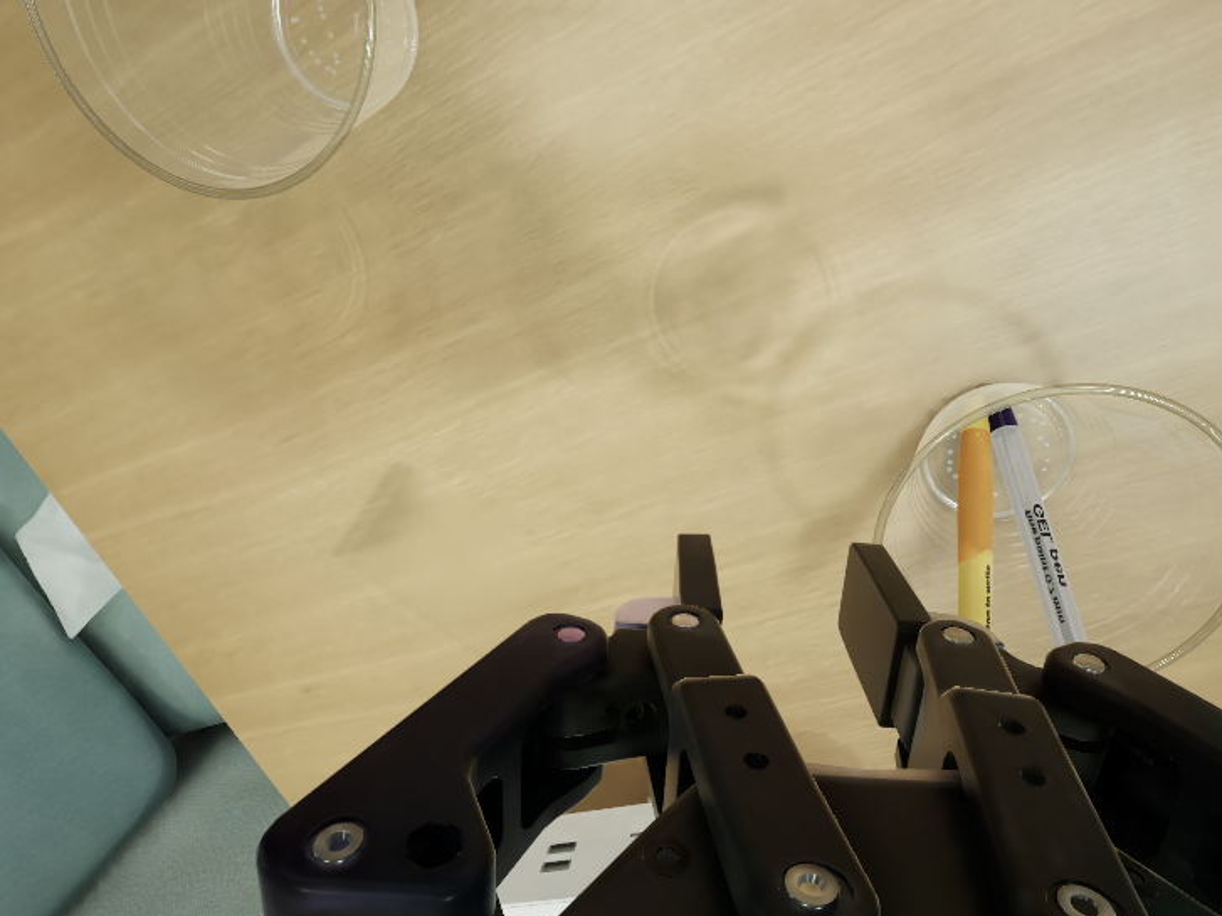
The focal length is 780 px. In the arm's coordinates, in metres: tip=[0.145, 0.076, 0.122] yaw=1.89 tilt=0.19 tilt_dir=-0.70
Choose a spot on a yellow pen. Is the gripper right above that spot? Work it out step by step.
Yellow pen: pixel (975, 575)
Going straight down, the gripper lands at: (784, 398)
Error right in the image ≈ 0.062 m
Error up in the image ≈ -0.029 m
Image right, in the arm's axes = (cos(yaw), sin(yaw)) = (cos(1.89), sin(1.89)) = (-0.314, 0.949)
Image up, in the arm's axes = (-sin(yaw), cos(yaw)) = (-0.949, -0.314)
Move = error right * image right + error up * image up = 0.062 * (-0.314, 0.949) + (-0.029) * (-0.949, -0.314) = (0.008, 0.068) m
Goal = tip + move = (0.145, 0.076) + (0.008, 0.068) = (0.153, 0.144) m
Distance to move = sqrt(0.008^2 + 0.068^2) = 0.068 m
Lined up (within 0.02 m)? 0.068 >= 0.02, so no
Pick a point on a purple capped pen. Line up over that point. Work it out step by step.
Purple capped pen: pixel (1054, 582)
Going straight down, the gripper lands at: (784, 398)
Error right in the image ≈ 0.085 m
Error up in the image ≈ -0.028 m
Image right, in the arm's axes = (cos(yaw), sin(yaw)) = (cos(1.89), sin(1.89)) = (-0.314, 0.949)
Image up, in the arm's axes = (-sin(yaw), cos(yaw)) = (-0.949, -0.314)
Move = error right * image right + error up * image up = 0.085 * (-0.314, 0.949) + (-0.028) * (-0.949, -0.314) = (0.000, 0.089) m
Goal = tip + move = (0.145, 0.076) + (0.000, 0.089) = (0.145, 0.165) m
Distance to move = sqrt(0.000^2 + 0.089^2) = 0.089 m
Lined up already (within 0.02 m)? 0.089 >= 0.02, so no
